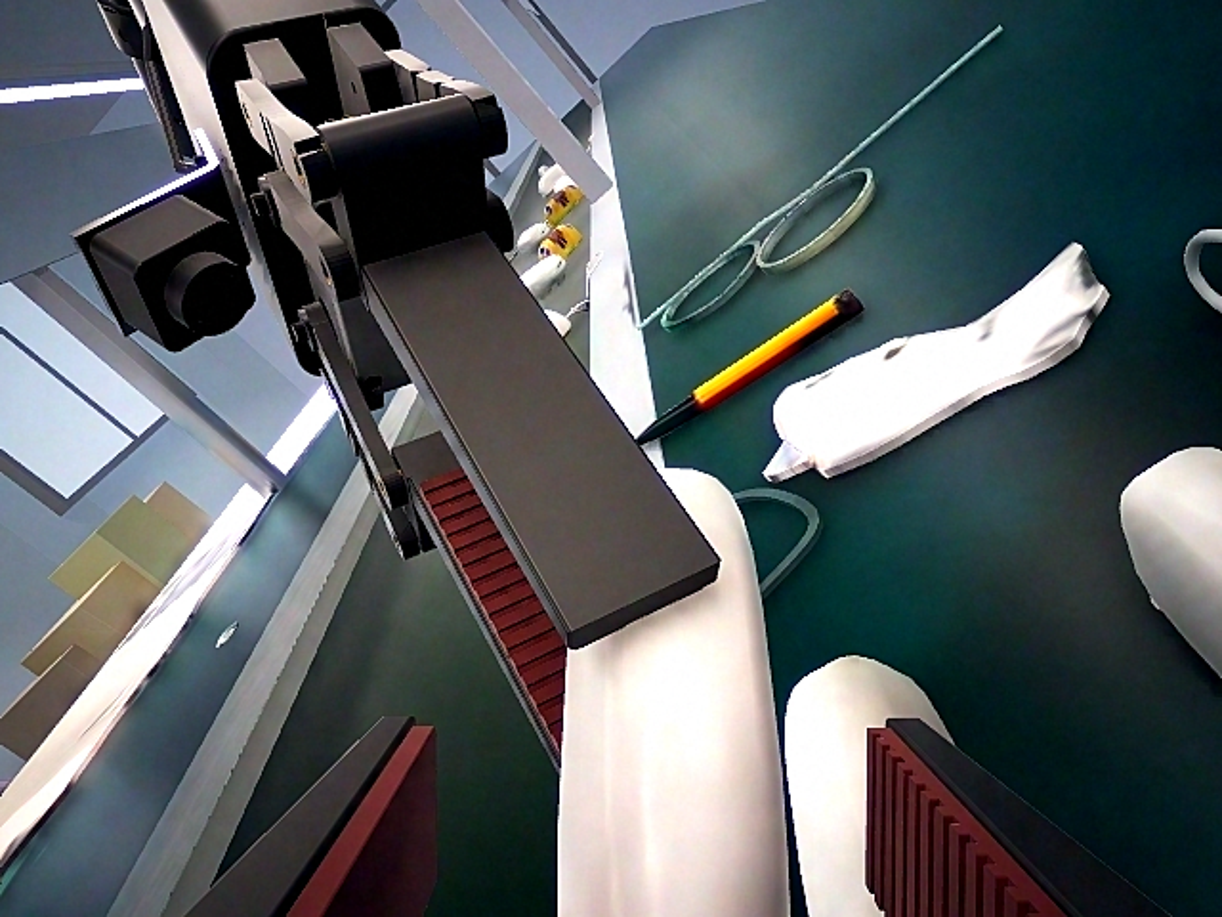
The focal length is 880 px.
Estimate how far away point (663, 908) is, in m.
0.10
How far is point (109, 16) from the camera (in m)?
0.35
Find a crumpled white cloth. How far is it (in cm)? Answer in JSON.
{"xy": [896, 377], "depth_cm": 32.1}
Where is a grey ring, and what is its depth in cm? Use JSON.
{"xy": [841, 182], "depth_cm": 53.5}
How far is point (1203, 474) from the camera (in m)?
0.15
